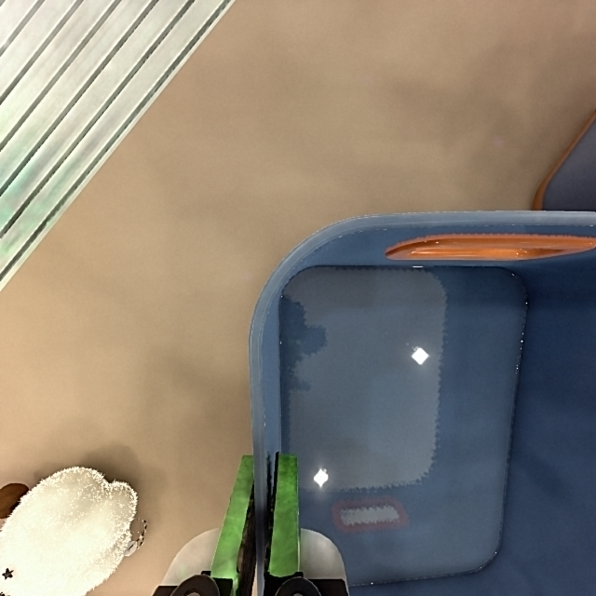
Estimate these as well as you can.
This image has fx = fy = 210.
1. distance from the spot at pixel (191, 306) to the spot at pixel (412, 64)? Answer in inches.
9.0 in
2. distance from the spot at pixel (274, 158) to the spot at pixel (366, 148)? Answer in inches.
2.6 in
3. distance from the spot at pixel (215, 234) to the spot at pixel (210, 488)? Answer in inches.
7.8 in
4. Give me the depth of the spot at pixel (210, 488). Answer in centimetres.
17.1 cm
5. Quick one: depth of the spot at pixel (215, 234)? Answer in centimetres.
15.1 cm
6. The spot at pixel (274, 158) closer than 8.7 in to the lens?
yes
